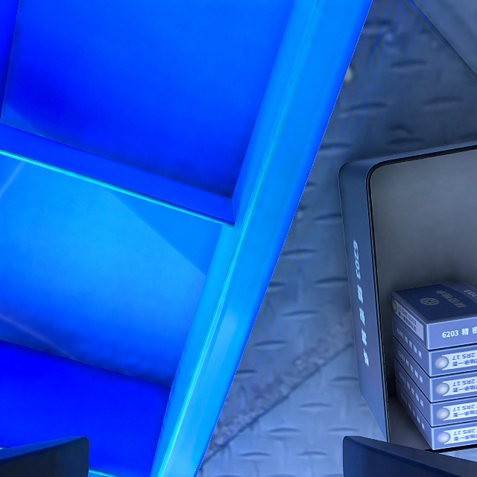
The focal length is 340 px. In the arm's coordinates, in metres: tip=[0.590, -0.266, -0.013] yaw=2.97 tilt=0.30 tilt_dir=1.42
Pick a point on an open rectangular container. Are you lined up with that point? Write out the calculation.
Open rectangular container: pixel (387, 242)
Going straight down, the gripper lands at: (222, 360)
Gap right in the picture ≈ 0.100 m
Gap up in the picture ≈ 0.018 m
Picture right, in the arm's axes = (cos(yaw), sin(yaw)) = (cos(2.97), sin(2.97)) = (-0.985, 0.171)
Picture up, in the arm's axes = (-sin(yaw), cos(yaw)) = (-0.171, -0.985)
Move = gap right × picture right + gap up × picture up = 0.100 × (-0.985, 0.171) + 0.018 × (-0.171, -0.985) = (-0.102, -0.001) m
New position = tip + move = (0.590, -0.266) + (-0.102, -0.001) = (0.488, -0.267) m
Length of the move = √((-0.102)² + (-0.001)²) = 0.102 m
Lined up (within 0.02 m)? 0.102 ≥ 0.02, so no
